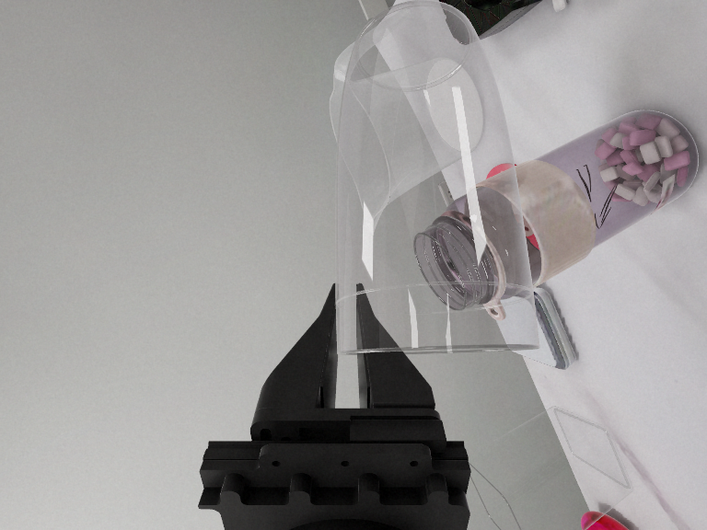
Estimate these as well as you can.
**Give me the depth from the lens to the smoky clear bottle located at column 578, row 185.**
26.2 centimetres

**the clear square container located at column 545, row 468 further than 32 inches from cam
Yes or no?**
no

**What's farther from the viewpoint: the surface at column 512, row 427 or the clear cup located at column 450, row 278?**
the surface at column 512, row 427

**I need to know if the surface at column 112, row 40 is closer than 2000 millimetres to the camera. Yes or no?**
yes

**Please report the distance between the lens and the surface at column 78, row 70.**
111.8 centimetres

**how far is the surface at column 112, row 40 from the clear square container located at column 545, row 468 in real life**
141.3 centimetres

